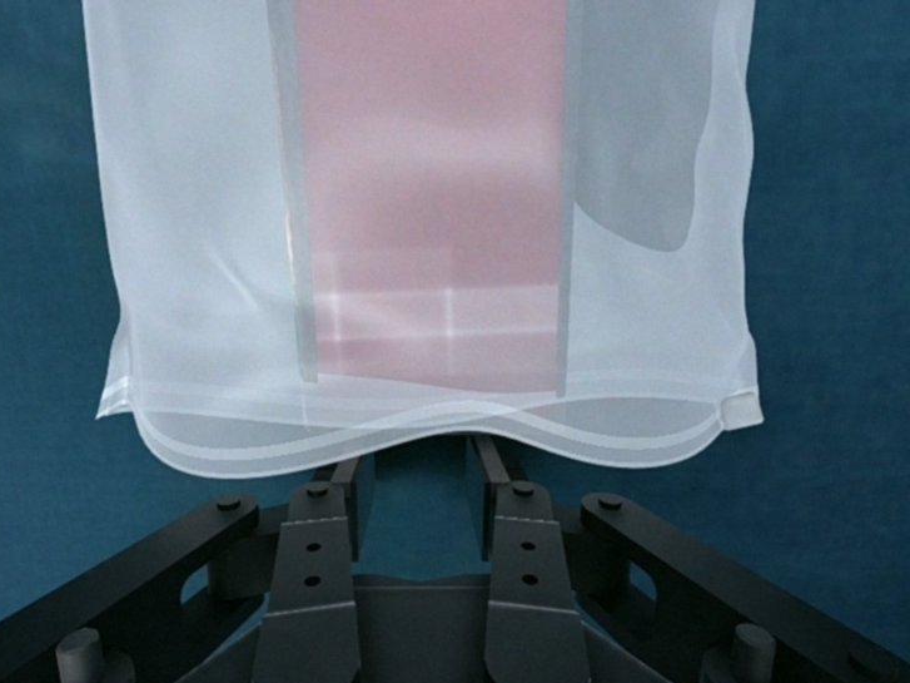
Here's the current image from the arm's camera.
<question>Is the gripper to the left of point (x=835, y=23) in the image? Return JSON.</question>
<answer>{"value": true}</answer>
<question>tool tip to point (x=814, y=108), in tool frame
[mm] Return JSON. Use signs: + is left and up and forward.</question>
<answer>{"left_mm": -117, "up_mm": 109, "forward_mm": 12}</answer>
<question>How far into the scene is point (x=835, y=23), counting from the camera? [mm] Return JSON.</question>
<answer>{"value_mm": 139}</answer>
